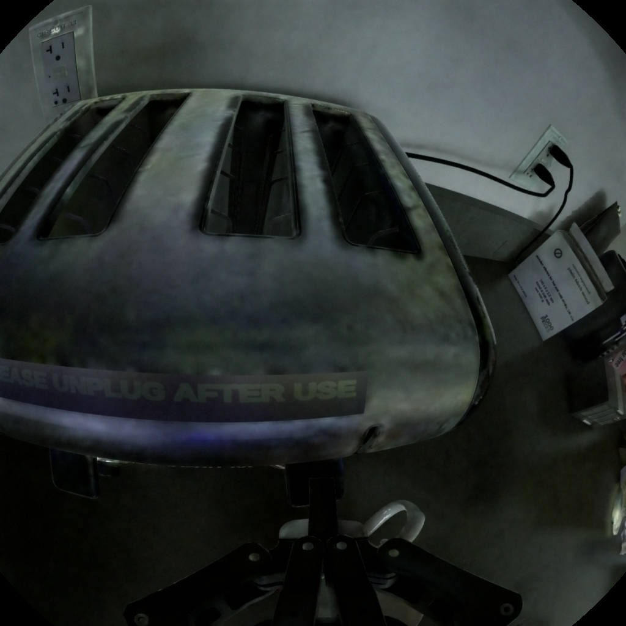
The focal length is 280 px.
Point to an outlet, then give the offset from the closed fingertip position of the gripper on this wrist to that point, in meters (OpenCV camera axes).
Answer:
(530, 159), offset (0.294, -0.300, 0.139)

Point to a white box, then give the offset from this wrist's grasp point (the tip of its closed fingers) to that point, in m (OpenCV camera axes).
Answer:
(568, 265), offset (0.417, -0.168, 0.198)

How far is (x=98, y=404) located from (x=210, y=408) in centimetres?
3.1

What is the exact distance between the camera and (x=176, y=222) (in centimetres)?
7.8

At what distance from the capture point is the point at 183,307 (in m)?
0.066

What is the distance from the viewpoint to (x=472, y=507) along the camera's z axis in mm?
225

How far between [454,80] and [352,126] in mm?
146

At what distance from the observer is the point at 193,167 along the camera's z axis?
92 mm

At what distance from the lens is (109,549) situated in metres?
0.131

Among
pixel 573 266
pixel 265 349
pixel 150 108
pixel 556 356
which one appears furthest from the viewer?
pixel 556 356

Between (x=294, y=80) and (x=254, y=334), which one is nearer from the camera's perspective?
(x=254, y=334)

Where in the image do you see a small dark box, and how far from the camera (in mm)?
[593, 394], 290 mm

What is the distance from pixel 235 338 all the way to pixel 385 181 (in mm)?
105

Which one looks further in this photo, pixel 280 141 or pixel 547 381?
pixel 547 381

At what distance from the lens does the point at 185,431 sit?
63mm

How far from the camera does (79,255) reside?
2.51 inches

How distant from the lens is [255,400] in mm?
66

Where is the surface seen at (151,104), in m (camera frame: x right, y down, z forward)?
(-0.111, -0.144, 0.133)

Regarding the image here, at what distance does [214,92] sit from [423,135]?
219mm

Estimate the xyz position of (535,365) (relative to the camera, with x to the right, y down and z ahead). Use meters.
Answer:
(0.364, 0.087, 0.352)
